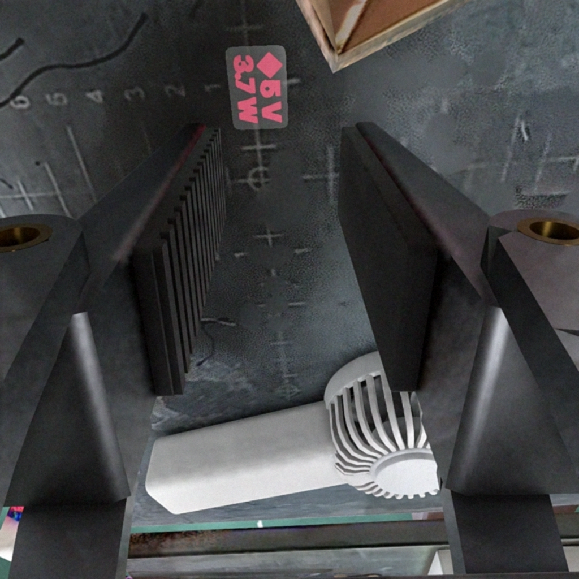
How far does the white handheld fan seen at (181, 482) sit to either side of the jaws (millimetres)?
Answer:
left by 42
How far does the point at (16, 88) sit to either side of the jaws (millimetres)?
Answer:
left by 66
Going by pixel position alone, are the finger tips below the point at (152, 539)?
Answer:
no
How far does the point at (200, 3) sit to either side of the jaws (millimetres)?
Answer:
left by 18
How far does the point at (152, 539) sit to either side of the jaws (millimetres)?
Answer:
left by 91
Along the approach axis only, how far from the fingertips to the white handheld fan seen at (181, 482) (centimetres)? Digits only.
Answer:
3.0
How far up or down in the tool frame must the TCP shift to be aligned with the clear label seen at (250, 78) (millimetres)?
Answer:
up by 17
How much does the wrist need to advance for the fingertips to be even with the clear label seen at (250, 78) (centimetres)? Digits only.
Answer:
2.4
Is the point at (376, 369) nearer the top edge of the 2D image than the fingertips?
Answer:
no
